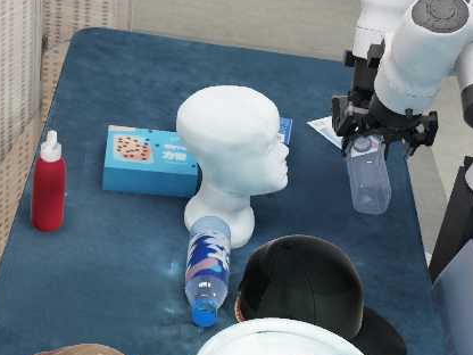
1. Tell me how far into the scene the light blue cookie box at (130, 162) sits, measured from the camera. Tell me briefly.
1.80 metres.
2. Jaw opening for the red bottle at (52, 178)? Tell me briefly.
Somewhere near 0.05 metres.
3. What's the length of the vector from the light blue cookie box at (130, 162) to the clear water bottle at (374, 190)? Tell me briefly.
approx 0.49 metres
